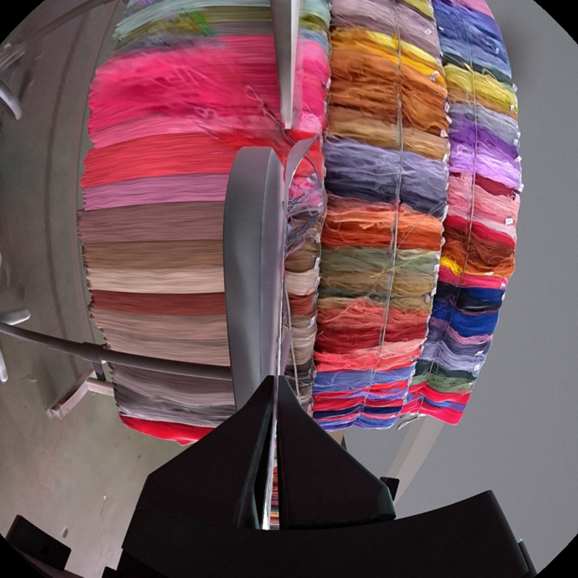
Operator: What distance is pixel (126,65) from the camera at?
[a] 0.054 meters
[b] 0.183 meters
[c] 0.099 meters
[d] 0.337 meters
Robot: d
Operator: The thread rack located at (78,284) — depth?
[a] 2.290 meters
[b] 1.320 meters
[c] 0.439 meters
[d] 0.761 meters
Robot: d
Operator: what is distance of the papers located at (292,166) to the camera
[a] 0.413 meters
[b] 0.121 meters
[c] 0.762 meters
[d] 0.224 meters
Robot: b
